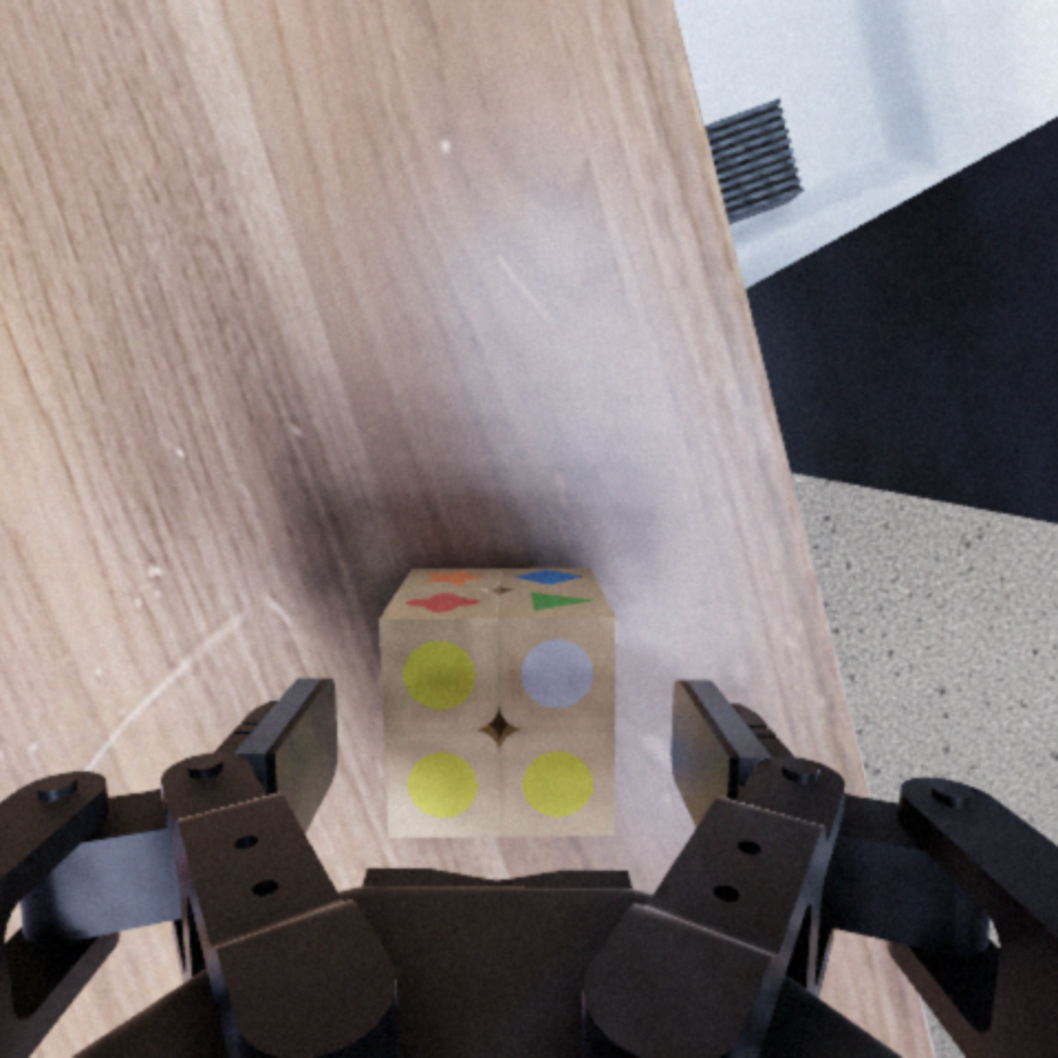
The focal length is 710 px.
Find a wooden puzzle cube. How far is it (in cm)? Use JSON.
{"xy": [501, 671], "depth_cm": 14.9}
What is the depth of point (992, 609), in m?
1.066
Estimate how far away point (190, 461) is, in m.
0.193
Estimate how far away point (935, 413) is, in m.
0.334
